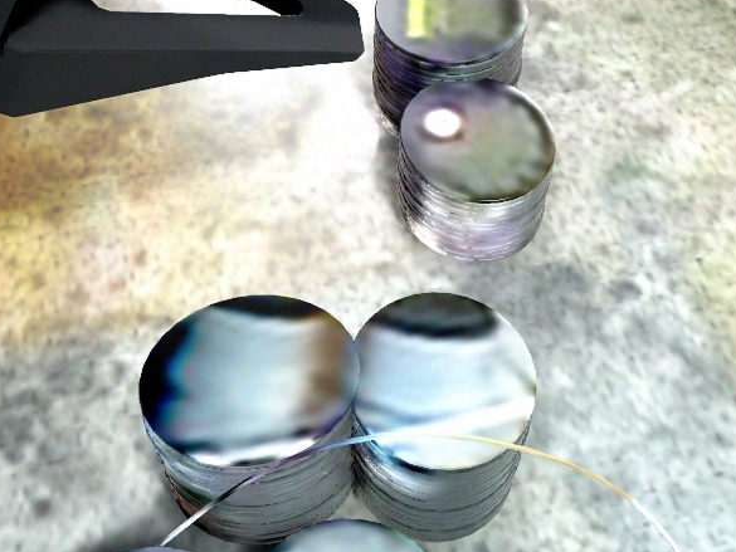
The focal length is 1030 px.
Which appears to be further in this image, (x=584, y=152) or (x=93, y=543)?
(x=584, y=152)

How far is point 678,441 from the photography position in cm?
23.6

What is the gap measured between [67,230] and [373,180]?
0.268ft

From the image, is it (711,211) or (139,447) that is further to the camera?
(711,211)

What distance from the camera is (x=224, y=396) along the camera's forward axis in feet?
0.641

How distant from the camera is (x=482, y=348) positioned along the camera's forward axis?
7.98 inches

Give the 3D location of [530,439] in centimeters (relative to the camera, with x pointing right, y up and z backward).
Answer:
(3.7, -3.7, -23.6)

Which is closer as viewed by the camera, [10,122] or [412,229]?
[412,229]

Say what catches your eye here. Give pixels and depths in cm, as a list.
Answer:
- short grey cylinder (503,160): 24.8 cm

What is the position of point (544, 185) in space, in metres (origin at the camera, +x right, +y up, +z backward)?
(0.042, 0.022, -0.249)

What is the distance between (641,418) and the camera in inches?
9.42

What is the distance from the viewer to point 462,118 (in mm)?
256

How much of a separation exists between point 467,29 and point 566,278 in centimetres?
6.8

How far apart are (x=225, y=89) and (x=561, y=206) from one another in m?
0.102

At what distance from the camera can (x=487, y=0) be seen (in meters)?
0.268

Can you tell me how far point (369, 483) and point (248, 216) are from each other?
0.090 m

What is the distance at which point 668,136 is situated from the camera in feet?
0.943

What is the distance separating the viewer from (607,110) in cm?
29.3
